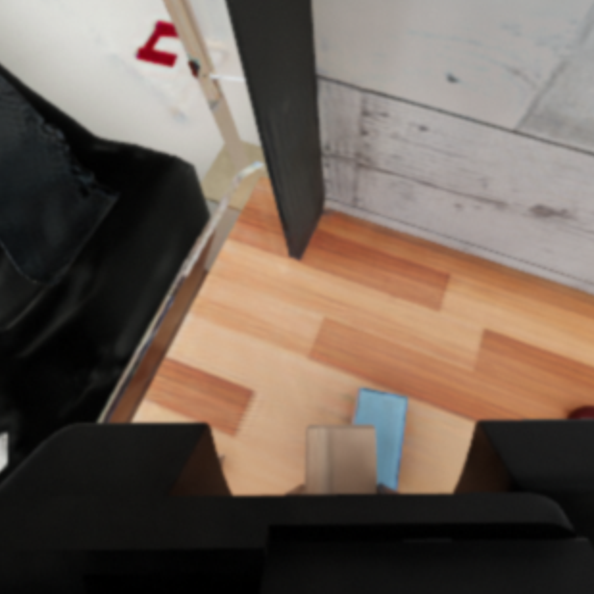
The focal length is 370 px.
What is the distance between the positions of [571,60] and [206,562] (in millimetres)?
157

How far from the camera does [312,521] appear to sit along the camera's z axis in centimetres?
3.5

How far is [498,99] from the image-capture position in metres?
0.126

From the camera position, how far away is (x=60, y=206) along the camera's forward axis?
0.283 meters

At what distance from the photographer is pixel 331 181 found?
234 millimetres

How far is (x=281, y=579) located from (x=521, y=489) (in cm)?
2.5

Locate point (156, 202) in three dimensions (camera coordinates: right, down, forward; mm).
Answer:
(-153, -121, 450)

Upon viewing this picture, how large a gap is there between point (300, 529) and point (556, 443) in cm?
3.1

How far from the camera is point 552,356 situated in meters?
0.224

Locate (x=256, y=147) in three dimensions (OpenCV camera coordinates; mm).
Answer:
(-79, -396, 910)

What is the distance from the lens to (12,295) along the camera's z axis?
0.947 feet

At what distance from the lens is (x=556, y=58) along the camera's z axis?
0.337 ft

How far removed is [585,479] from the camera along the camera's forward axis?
1.44 inches

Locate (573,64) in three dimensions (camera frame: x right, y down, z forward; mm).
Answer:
(94, -79, 102)

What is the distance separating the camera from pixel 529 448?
0.041 meters

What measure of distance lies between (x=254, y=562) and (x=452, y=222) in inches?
8.90
